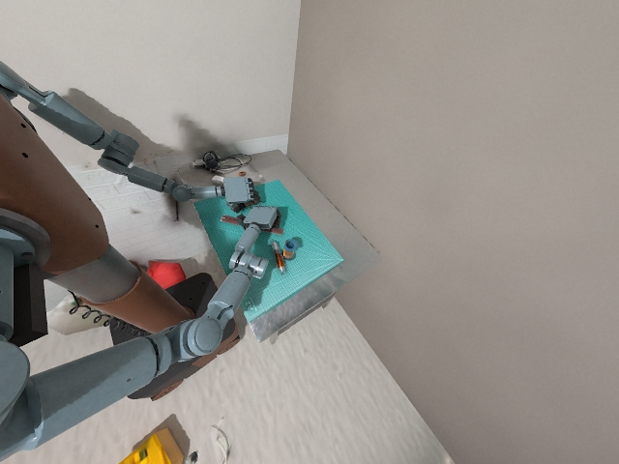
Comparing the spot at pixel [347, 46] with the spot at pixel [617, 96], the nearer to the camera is the spot at pixel [617, 96].
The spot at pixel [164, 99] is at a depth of 83 centimetres.
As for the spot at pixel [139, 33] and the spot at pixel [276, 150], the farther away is the spot at pixel [276, 150].
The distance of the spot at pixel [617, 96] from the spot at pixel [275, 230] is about 92 centimetres.
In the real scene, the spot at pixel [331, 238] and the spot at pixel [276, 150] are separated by 76 centimetres, point to point.
